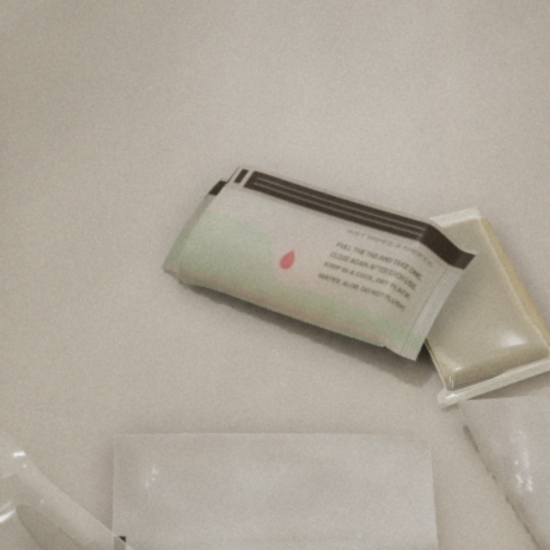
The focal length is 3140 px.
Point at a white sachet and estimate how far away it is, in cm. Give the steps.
Position in the image: (292, 509)
Endpoints: (113, 499), (434, 499)
Size in the image = 434 - 113 = 321 px
Physical size ≈ 9.3 cm
Distance from the camera = focal length * physical size / size in the image = 3140 * 9.3 / 321 = 91.0 cm
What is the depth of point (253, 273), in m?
0.961
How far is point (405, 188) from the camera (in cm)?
100.3
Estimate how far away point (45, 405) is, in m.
0.945
